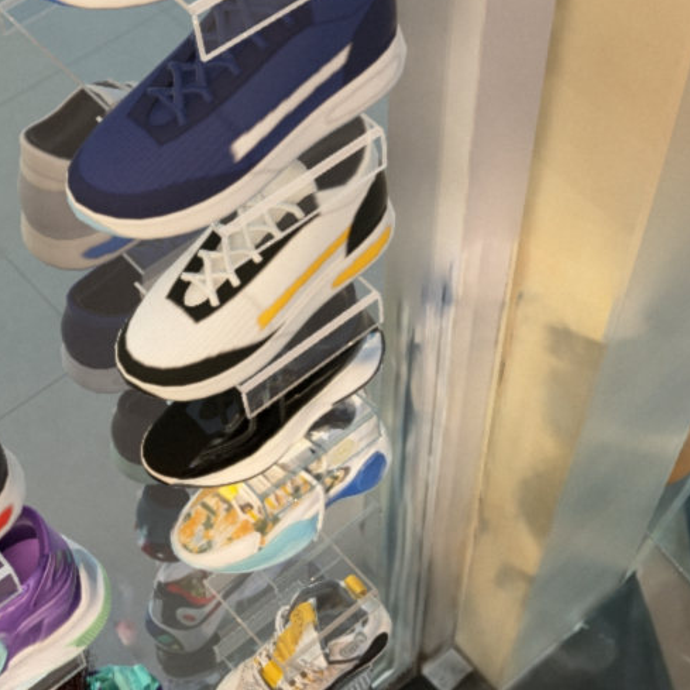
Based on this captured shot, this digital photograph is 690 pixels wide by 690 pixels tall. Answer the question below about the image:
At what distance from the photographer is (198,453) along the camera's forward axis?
40.52 inches

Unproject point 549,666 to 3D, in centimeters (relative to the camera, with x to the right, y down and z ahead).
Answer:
(30.9, 48.6, 207.4)

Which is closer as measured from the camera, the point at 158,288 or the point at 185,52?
the point at 185,52

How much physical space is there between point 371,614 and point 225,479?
45.0 cm

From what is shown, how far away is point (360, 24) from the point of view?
0.78 metres

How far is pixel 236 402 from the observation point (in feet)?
3.41

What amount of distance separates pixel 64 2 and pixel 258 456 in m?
0.48

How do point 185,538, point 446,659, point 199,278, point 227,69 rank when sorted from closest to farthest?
point 227,69, point 199,278, point 185,538, point 446,659

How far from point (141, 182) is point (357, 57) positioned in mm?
146

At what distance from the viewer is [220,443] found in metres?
1.03

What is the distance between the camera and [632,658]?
2080 millimetres

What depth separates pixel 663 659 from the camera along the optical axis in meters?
2.08

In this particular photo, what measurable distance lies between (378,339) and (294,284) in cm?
20.4

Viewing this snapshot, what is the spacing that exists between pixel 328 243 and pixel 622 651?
1.36 m

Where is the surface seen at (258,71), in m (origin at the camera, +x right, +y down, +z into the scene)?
(-0.047, -0.148, 0.754)

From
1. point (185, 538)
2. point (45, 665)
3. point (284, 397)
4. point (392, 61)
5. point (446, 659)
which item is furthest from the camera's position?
point (446, 659)

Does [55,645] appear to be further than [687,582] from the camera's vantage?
No

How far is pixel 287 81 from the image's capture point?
0.76 meters

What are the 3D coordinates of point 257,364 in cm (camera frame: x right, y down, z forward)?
(-5.8, 1.3, 91.3)

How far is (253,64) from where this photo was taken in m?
0.75

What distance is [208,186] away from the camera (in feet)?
2.50

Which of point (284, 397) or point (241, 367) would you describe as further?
point (284, 397)

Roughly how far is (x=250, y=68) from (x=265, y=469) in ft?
1.26
